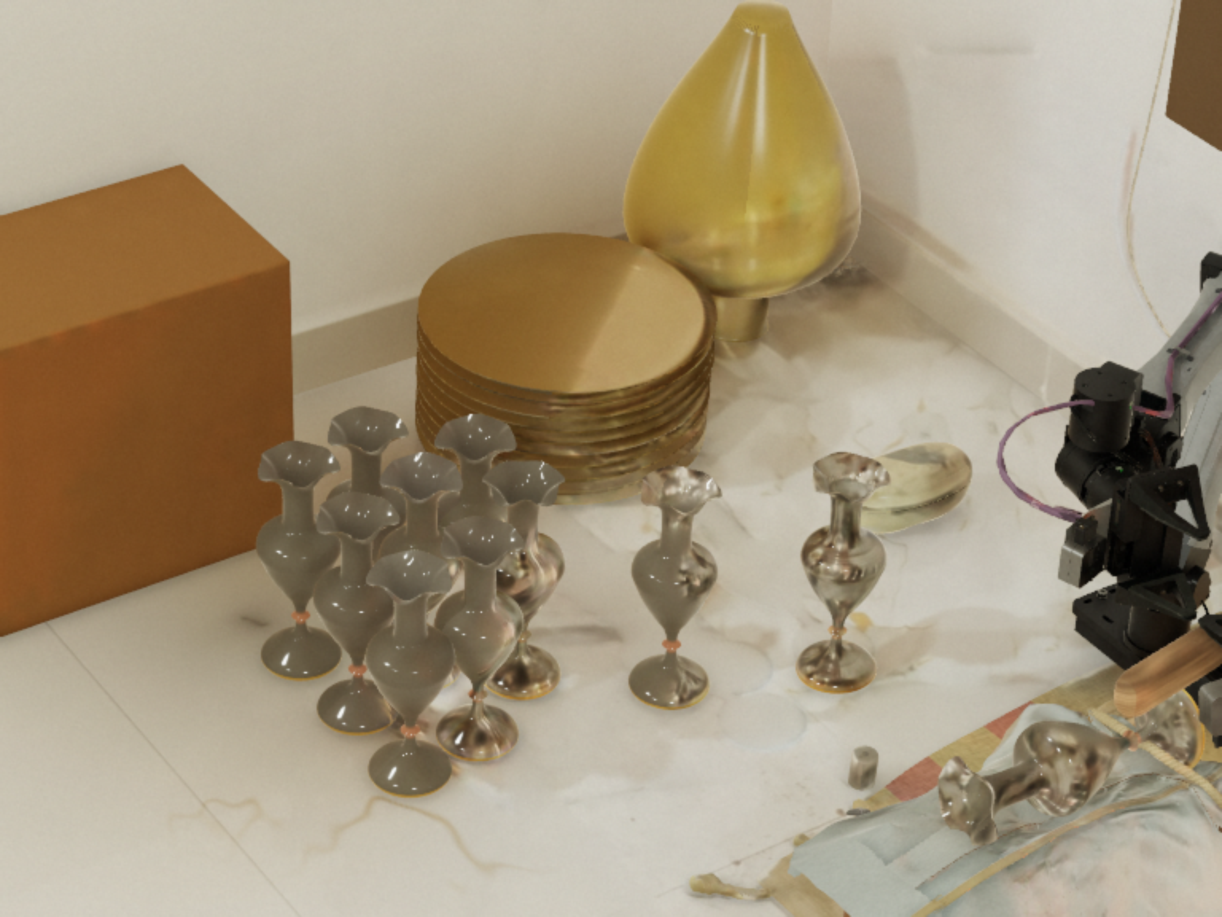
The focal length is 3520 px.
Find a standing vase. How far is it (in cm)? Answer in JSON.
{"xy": [840, 578], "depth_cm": 353.5}
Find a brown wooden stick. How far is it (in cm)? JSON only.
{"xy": [1173, 677], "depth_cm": 306.9}
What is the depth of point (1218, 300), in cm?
341.8
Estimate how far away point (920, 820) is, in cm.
309.2
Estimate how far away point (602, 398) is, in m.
3.808
